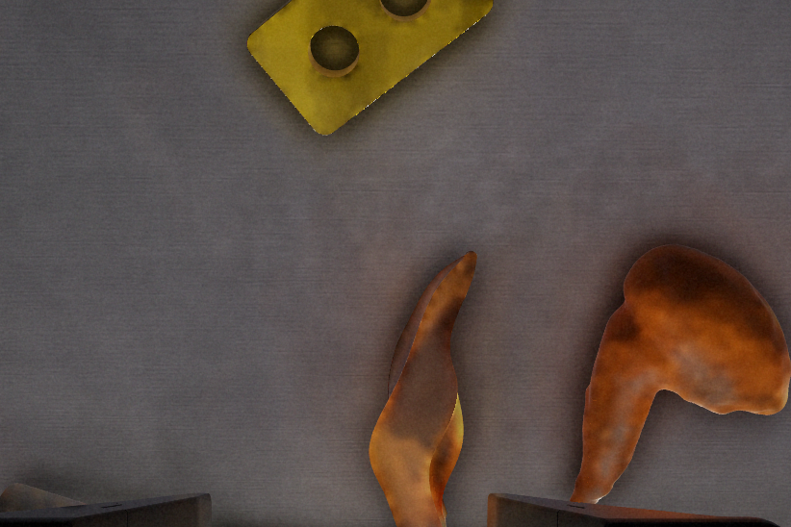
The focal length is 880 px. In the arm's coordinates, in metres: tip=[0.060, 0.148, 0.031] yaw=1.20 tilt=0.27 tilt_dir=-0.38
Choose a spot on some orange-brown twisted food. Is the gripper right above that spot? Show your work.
Orange-brown twisted food: pixel (432, 418)
Spot straight below the gripper: (353, 405)
Gap right in the picture ~ 0.020 m
Gap up in the picture ~ 0.009 m
Picture right, in the arm's axes = (cos(yaw), sin(yaw)) = (cos(1.20), sin(1.20)) = (0.362, 0.932)
Picture up, in the arm's axes = (-sin(yaw), cos(yaw)) = (-0.932, 0.362)
Move = gap right * picture right + gap up * picture up = 0.020 * (0.362, 0.932) + 0.009 * (-0.932, 0.362) = (-0.001, 0.022) m
Target = tip + move = (0.060, 0.148) + (-0.001, 0.022) = (0.059, 0.170) m
Length of the move = sqrt((-0.001)**2 + 0.022**2) = 0.022 m
Lined up (within 0.02 m)? 0.022 >= 0.02, so no
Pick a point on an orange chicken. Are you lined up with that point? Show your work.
Orange chicken: pixel (693, 316)
Spot straight below the gripper: (353, 405)
Gap right in the picture ~ 0.080 m
Gap up in the picture ~ 0.037 m
Picture right, in the arm's axes = (cos(yaw), sin(yaw)) = (cos(1.20), sin(1.20)) = (0.362, 0.932)
Picture up, in the arm's axes = (-sin(yaw), cos(yaw)) = (-0.932, 0.362)
Move = gap right * picture right + gap up * picture up = 0.080 * (0.362, 0.932) + 0.037 * (-0.932, 0.362) = (-0.006, 0.088) m
Target = tip + move = (0.060, 0.148) + (-0.006, 0.088) = (0.054, 0.236) m
Length of the move = sqrt((-0.006)**2 + 0.088**2) = 0.088 m
Lined up (within 0.02 m)? 0.088 >= 0.02, so no
